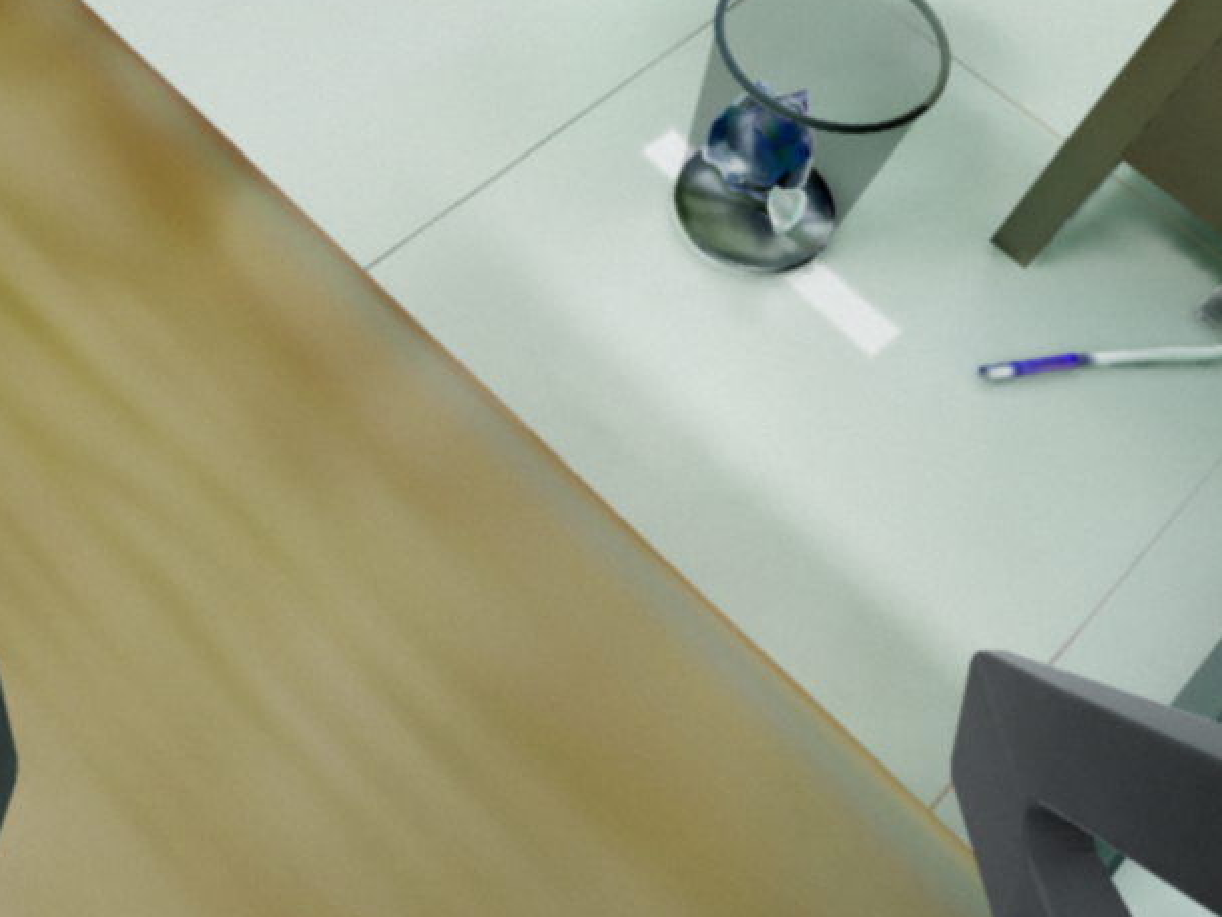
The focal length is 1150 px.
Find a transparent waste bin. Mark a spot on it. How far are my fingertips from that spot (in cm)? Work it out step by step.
Where the fingertips would meet: at (483, 708), depth ≈ 10.8 cm
Transparent waste bin: at (867, 37), depth ≈ 121.8 cm
Ahead = object depth - fingertip depth = 121.8 - 10.8 = 111.0 cm
Right of the fingertips ≈ 38.5 cm
Down from the fingertips ≈ -49.7 cm
Distance = √(ahead² + right² + down²) = √(111.0² + 38.5² + (-49.7)²) = 127.6 cm
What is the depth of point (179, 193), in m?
0.40
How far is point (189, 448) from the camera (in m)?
0.36
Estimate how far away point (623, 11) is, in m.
1.47
